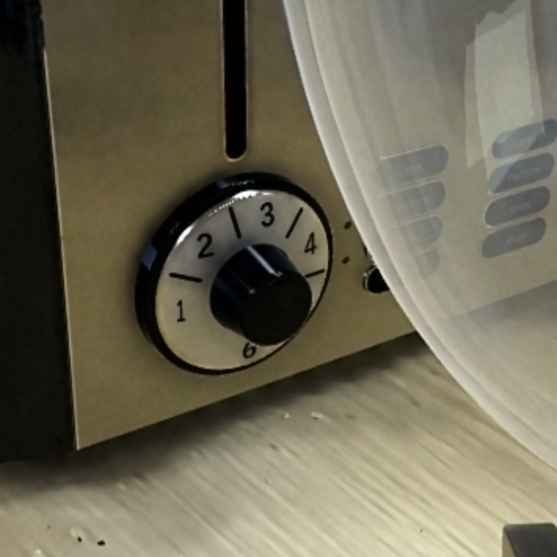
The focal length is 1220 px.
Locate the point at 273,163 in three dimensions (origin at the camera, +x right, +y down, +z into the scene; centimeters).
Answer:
(-0.1, -2.7, 28.2)

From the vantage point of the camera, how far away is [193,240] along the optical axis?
0.894 ft

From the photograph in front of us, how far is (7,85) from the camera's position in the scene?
0.789 ft

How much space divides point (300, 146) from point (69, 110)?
0.194 ft

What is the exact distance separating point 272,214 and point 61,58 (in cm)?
6.3

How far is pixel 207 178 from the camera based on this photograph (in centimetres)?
27.4

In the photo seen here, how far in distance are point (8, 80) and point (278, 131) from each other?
0.215 feet

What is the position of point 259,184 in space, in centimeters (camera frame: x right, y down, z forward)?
(-0.4, -2.1, 27.7)

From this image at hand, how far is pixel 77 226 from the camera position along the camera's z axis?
0.860 feet

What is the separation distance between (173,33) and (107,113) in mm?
22

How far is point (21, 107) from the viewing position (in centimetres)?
24.4

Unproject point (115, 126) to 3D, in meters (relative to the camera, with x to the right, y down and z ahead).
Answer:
(-0.034, -0.032, 0.256)

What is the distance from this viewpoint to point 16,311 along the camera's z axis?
0.874 feet

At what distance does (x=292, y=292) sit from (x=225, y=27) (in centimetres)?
6.1

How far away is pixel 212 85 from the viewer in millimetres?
264

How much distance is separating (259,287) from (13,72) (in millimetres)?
71

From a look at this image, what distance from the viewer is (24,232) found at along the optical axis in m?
0.26

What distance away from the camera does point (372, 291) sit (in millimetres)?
316
